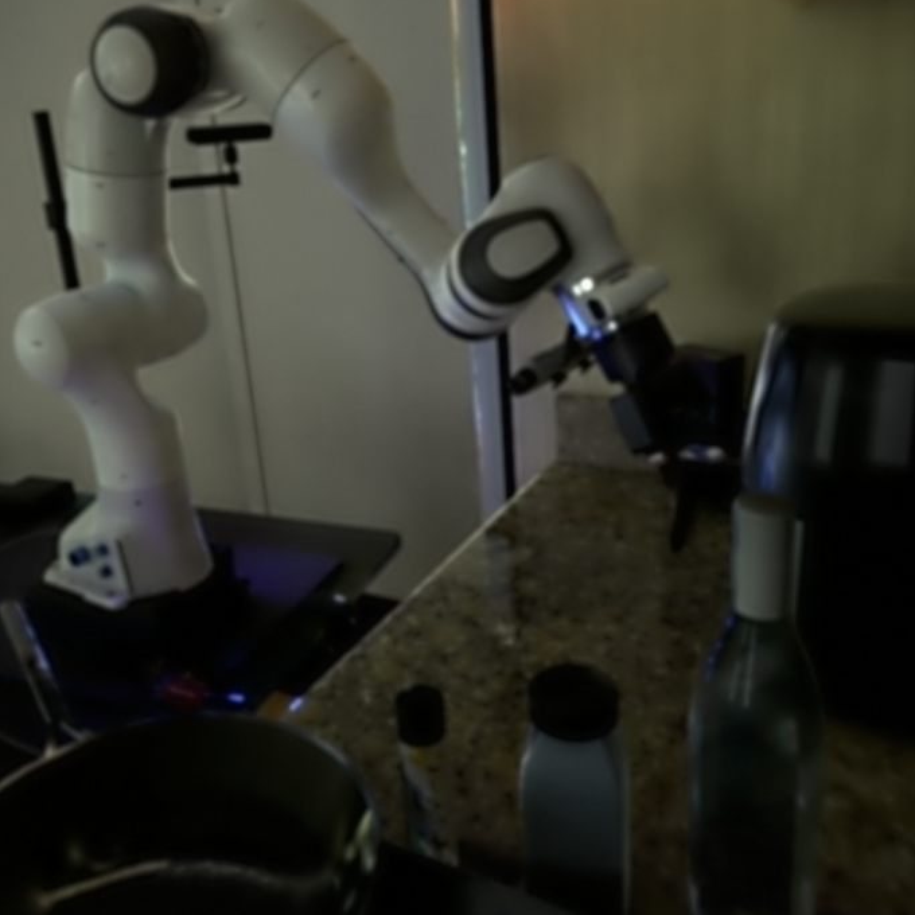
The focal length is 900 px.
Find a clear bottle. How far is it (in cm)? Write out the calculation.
Position in the image: (774, 766)
Edges: (689, 760), (824, 762)
Size in the image = √((824 − 689)² + (762 − 760)²) = 135 px
Actual size ≈ 6.8 cm
Depth = focal length × actual size ÷ size in the image = 900 × 6.8 ÷ 135 = 45.3 cm
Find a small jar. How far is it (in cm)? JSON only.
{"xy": [427, 786], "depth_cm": 58.3}
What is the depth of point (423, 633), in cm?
91.1
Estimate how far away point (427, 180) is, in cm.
231.7
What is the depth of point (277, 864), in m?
0.548
